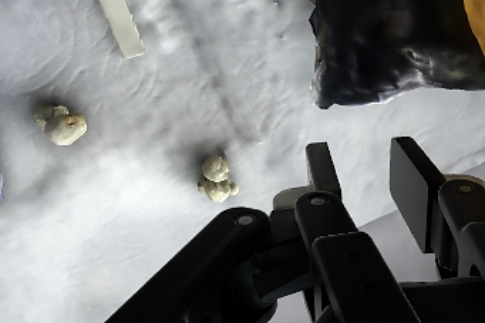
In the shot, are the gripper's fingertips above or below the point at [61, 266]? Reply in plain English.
In the shot, the gripper's fingertips are above the point at [61, 266].
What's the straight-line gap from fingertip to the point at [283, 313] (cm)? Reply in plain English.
About 13.2 centimeters straight-line.
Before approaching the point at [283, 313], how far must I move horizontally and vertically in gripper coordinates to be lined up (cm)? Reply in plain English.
Move 2.2 centimeters left and 11.5 centimeters down.
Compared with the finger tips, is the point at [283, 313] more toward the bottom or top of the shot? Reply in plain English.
The point at [283, 313] is closer to the bottom edge than the finger tips.
